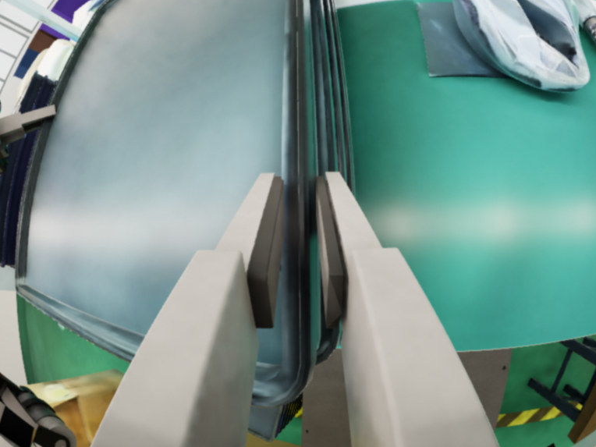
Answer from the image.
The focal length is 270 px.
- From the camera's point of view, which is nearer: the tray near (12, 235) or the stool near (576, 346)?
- The tray
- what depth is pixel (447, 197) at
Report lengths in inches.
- 7.6in
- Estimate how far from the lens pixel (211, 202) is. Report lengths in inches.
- 3.8in
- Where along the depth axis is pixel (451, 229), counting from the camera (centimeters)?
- 19.0cm
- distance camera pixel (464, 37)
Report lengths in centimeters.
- 19.7cm
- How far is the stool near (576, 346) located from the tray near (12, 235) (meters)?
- 1.441m
